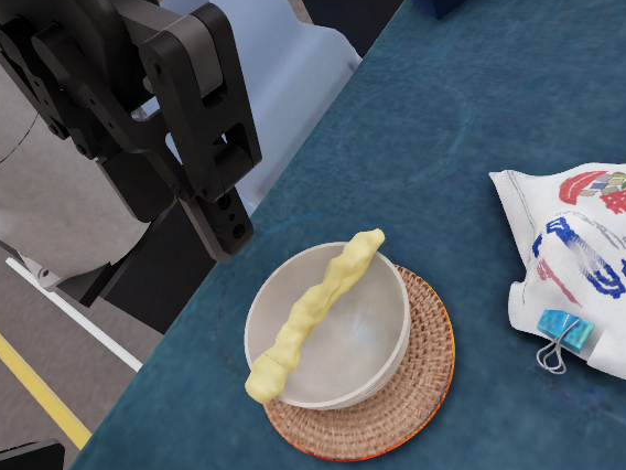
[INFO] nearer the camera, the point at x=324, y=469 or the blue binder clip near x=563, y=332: blue binder clip near x=563, y=332
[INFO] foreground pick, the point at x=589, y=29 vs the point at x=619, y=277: point at x=619, y=277
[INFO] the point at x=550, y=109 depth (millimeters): 450
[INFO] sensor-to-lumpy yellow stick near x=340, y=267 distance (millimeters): 352
